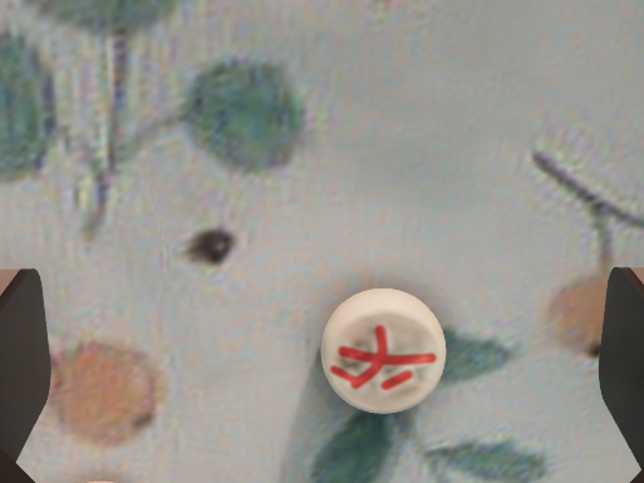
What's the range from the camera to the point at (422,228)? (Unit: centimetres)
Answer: Maybe 18.6 centimetres.
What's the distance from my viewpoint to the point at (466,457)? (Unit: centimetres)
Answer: I'd say 20.5 centimetres.
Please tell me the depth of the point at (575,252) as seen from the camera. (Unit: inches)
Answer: 7.4 inches.
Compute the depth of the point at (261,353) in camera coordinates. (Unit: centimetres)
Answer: About 19.6 centimetres from the camera.
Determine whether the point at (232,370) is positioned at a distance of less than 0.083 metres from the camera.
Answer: No
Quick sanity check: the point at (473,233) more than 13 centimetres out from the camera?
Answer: Yes
